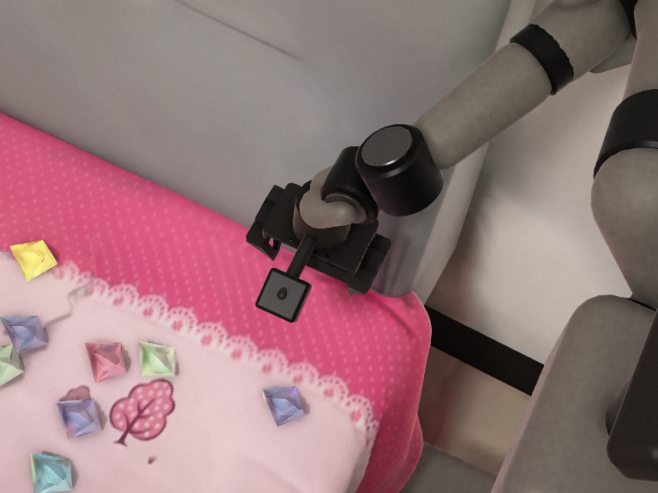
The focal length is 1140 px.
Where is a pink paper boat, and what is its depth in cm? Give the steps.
Pixel: (105, 359)
Edge pixels: (102, 342), (111, 377)
Span in pixels = √((111 − 102)² + (377 − 342)²) = 36 px
Physical span ≈ 4.2 cm
Depth = focal length × physical span / span in pixels = 1140 × 4.2 / 36 = 133.0 cm
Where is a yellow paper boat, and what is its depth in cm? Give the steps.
Pixel: (26, 259)
Edge pixels: (26, 243), (42, 272)
Span in pixels = √((42 − 26)² + (272 − 243)²) = 33 px
Physical span ≈ 4.1 cm
Depth = focal length × physical span / span in pixels = 1140 × 4.1 / 33 = 141.6 cm
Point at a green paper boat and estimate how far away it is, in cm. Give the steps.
Pixel: (163, 362)
Edge pixels: (139, 358), (175, 359)
Span in pixels = √((175 − 139)² + (359 − 358)²) = 36 px
Physical span ≈ 4.2 cm
Depth = focal length × physical span / span in pixels = 1140 × 4.2 / 36 = 133.0 cm
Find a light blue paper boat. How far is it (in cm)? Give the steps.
Pixel: (44, 479)
Edge pixels: (32, 473), (71, 471)
Span in pixels = √((71 − 32)² + (473 − 471)²) = 39 px
Physical span ≈ 4.3 cm
Depth = focal length × physical span / span in pixels = 1140 × 4.3 / 39 = 125.7 cm
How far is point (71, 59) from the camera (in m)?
1.31
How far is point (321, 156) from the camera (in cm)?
123.5
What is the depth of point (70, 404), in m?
1.27
